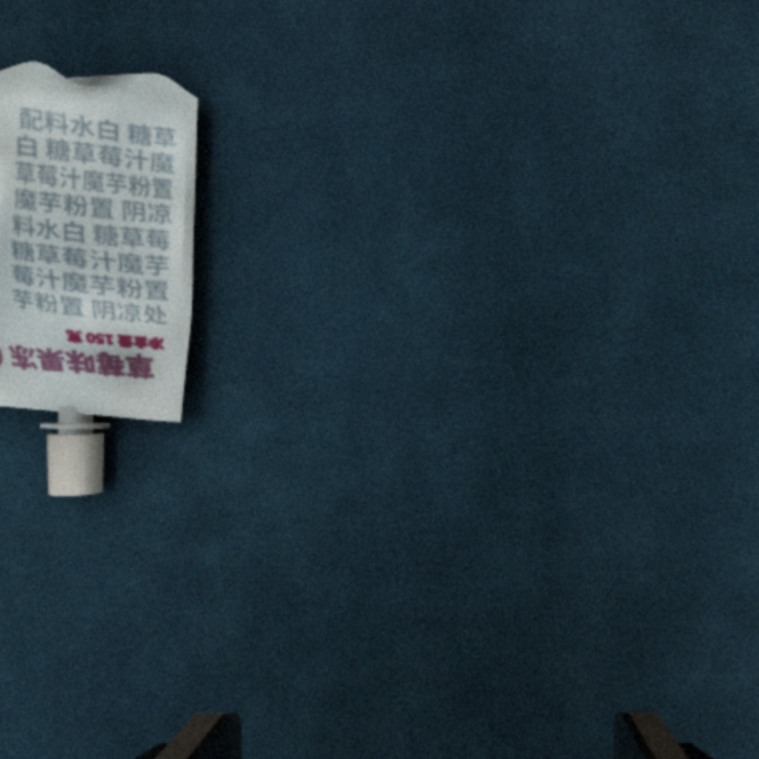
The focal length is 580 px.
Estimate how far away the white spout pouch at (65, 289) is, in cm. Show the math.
Physical size ≈ 11.4 cm
Edge pixels: (61, 433), (72, 78)
Size in pixels = sqrt((72 - 61)^2 + (433 - 78)^2) = 355 px
Distance = focal length * physical size / size in pixels = 580 * 11.4 / 355 = 18.6 cm
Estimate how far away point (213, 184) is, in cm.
20.6
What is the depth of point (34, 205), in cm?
18.4
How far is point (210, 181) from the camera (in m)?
0.206
